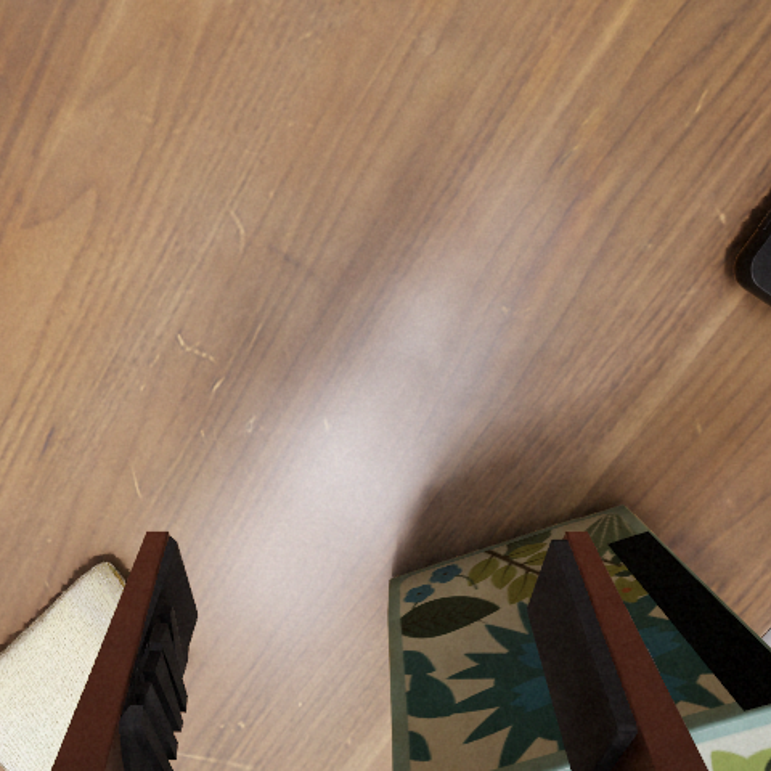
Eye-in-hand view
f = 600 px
Q1. Is the surface at (580, 74) on the gripper's line, within 48 mm? Return a boolean.
A1. False

Q2. How far does the surface at (461, 686) sit from the gripper fingertips? Give it in millimeters. Use a full sentence.
A2. The straight-line distance between the gripper tips and the surface at (461, 686) is 101 mm.

Q3. Robot, is the surface at (672, 98) under 400 mm from your finger tips? Return a boolean.
A3. True

Q4. how far till the fingertips are even with the surface at (580, 74)
Give it in millimeters. Use a full sentence.
A4. Ignoring sideways offset, the surface at (580, 74) is ahead of the fingertips along the tool axis by 192 mm.

